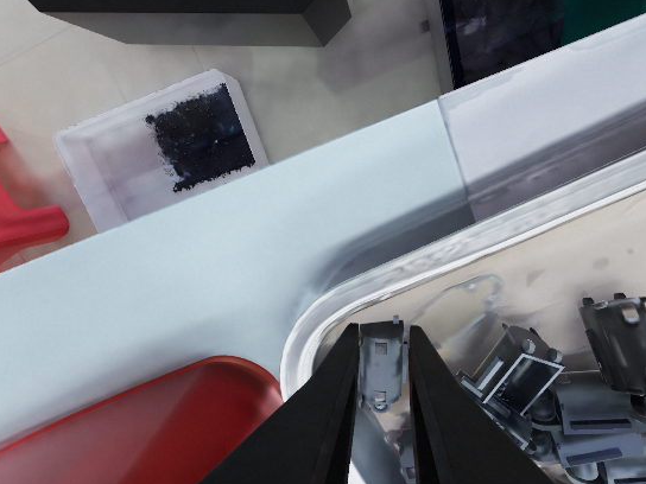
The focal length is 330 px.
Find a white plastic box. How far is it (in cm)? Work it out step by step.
Location: (121, 191)
Edges: (73, 184), (250, 112)
Span in pixels = √((250 − 73)² + (184 − 112)²) = 191 px
True span ≈ 50.6 cm
Distance from the camera = focal length × true span ÷ span in pixels = 330 × 50.6 ÷ 191 = 87.4 cm
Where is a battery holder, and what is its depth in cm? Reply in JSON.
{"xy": [388, 345], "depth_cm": 10.7}
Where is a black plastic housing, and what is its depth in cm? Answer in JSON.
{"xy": [621, 350], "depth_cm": 9.6}
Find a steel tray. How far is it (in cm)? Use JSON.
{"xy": [320, 317], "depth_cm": 10.3}
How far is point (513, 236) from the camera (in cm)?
9.2
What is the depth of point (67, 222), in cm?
97.6
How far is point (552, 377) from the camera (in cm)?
10.0
